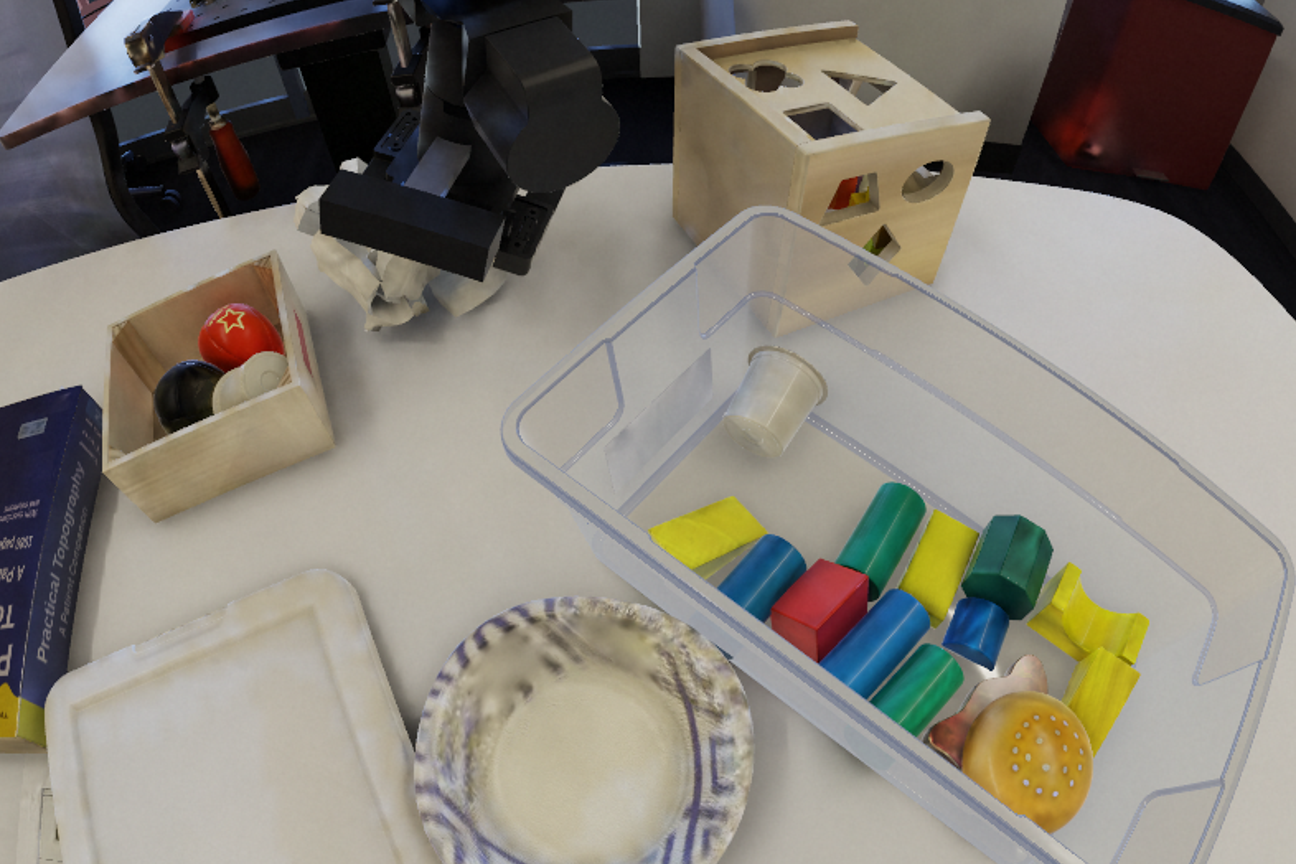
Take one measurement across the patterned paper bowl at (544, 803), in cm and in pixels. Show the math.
Actual span ≈ 14.5 cm
Edges: (413, 763), (753, 763)
Apparent span = 753 − 413 = 340 px
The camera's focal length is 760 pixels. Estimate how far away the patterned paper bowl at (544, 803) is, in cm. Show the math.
Depth = focal length × actual span / apparent span = 760 × 14.5 / 340 = 32.4 cm
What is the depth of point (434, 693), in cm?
33.1
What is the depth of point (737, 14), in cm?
133.3
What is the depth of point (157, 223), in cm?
178.6
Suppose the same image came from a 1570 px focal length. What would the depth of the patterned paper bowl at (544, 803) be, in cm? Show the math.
Depth = focal length × actual span / apparent span = 1570 × 14.5 / 340 = 67.0 cm
